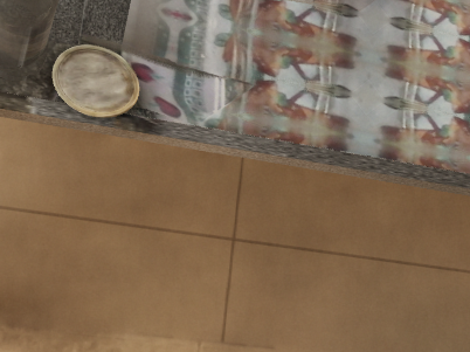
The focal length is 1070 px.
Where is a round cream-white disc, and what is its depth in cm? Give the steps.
Location: (90, 69)
Opposite edges: (53, 67), (138, 95)
Size in the image = sqrt((138 - 53)^2 + (95 - 67)^2) = 89 px
Real size ≈ 10.4 cm
Depth = focal length * real size / size in the image = 1070 * 10.4 / 89 = 125.0 cm
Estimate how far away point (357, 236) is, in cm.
230.8
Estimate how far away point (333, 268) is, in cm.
227.5
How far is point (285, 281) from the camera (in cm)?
223.1
